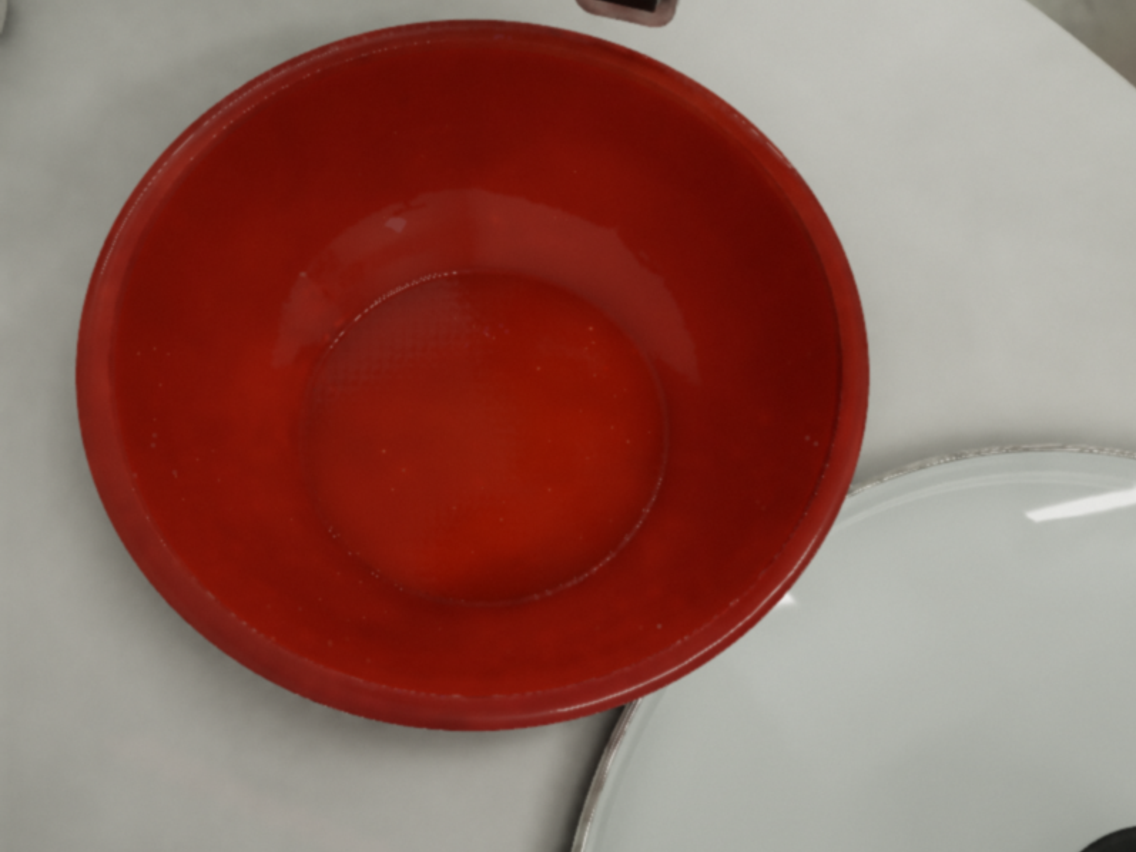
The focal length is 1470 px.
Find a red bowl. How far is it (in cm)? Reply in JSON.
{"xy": [475, 433], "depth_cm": 35.2}
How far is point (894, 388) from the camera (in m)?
0.378
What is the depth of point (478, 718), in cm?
27.2
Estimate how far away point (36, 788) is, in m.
0.306
